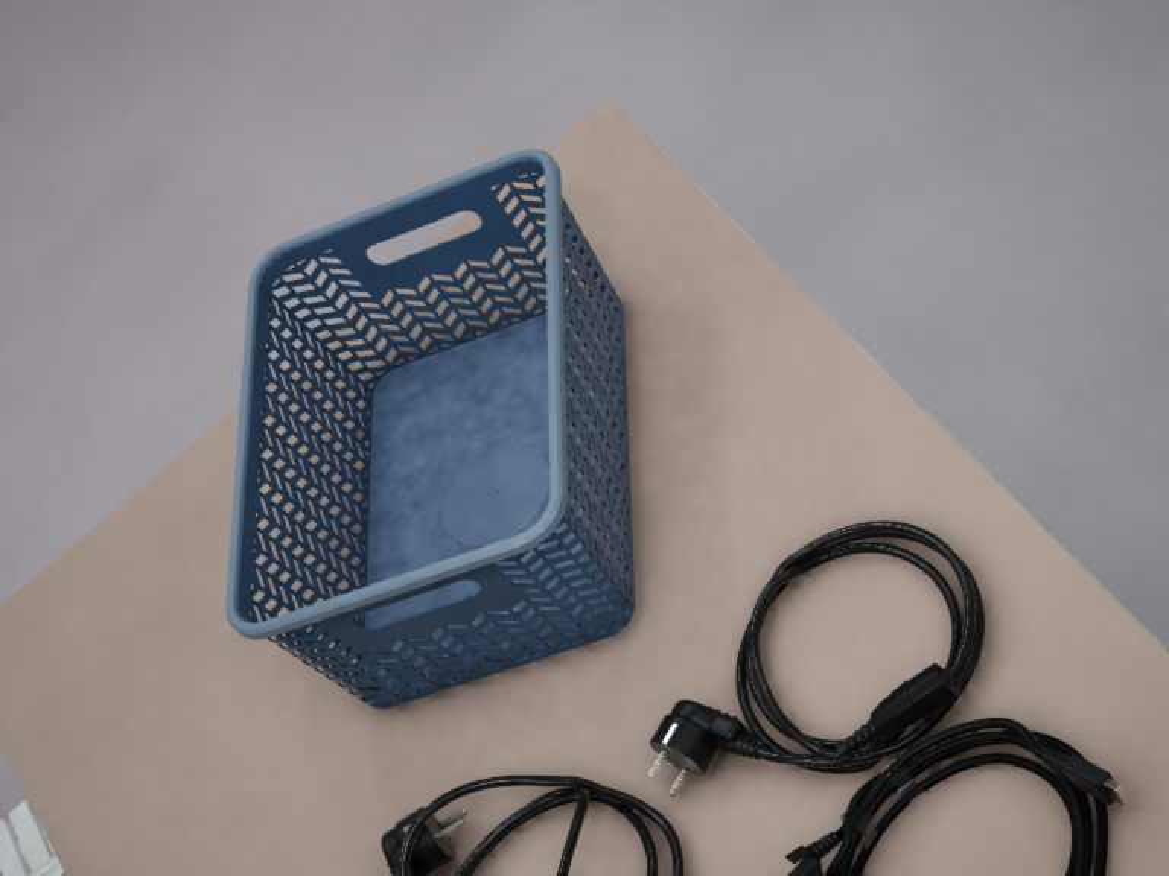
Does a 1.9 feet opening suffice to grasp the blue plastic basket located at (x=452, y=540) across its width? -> yes
